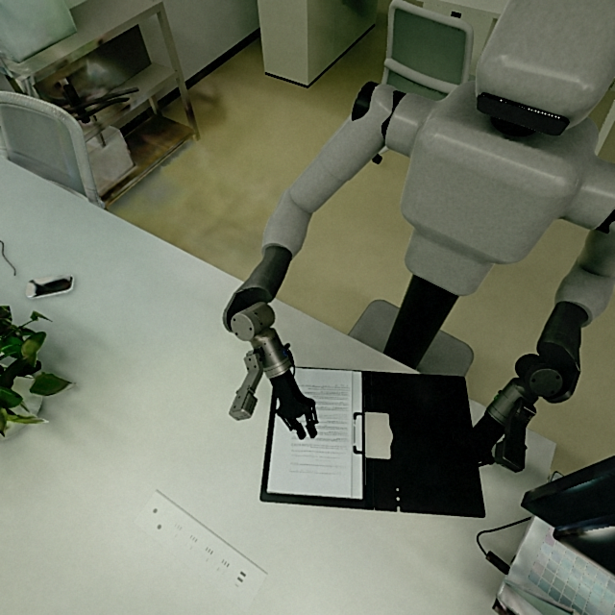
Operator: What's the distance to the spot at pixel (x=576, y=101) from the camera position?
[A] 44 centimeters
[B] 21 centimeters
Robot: [A] 44 centimeters
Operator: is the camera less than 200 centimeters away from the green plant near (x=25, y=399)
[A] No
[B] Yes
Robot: [B] Yes
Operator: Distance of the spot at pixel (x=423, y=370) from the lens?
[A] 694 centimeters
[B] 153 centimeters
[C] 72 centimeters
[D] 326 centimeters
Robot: [B] 153 centimeters
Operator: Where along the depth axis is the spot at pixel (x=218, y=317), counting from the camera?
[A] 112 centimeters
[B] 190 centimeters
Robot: [A] 112 centimeters
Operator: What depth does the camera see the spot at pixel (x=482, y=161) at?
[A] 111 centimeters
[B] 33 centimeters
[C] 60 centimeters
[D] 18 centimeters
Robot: [C] 60 centimeters
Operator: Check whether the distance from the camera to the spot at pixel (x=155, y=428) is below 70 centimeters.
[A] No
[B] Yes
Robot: [A] No
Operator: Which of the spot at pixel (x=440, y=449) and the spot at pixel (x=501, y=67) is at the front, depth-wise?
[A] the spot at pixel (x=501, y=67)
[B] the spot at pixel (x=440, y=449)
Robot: [A] the spot at pixel (x=501, y=67)
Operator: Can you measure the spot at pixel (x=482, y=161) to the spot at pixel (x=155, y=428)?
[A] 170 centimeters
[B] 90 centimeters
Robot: [B] 90 centimeters
